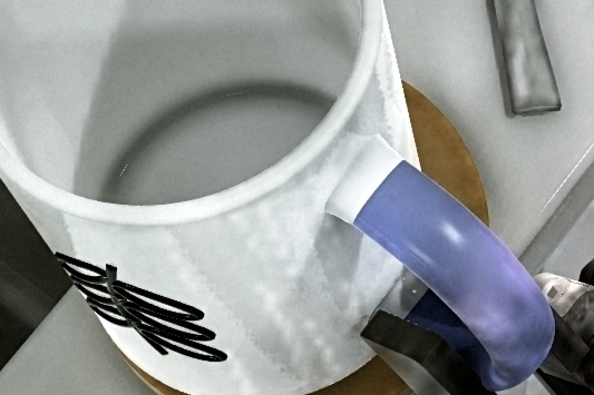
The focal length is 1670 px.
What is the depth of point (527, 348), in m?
0.31
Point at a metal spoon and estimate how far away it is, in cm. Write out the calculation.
Location: (518, 28)
Endpoints: (503, 59), (547, 52)
Span in pixels = √((547 - 503)² + (59 - 52)²) = 45 px
Actual span ≈ 1.1 cm
Distance = focal length · actual span / span in pixels = 1670 · 1.1 / 45 = 40.8 cm
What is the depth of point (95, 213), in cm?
28.8
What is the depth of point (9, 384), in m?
0.41
